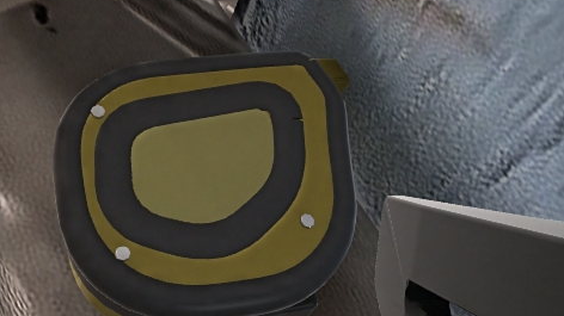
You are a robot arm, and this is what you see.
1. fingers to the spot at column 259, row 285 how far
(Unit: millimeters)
Roughly 63mm.
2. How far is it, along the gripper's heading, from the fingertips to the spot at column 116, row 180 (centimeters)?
6.2cm in the pointing direction.
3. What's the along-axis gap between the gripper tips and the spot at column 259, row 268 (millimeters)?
Roughly 50mm ahead of the tips.
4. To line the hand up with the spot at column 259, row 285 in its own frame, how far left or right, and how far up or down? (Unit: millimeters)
Move the gripper 20mm right and 37mm down.
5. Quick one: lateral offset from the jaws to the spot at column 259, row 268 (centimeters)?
My estimate is 2.0cm right.
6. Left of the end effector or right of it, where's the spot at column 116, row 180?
My answer: left.
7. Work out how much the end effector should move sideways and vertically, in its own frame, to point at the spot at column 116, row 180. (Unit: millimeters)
Shift 12mm left and 19mm down.
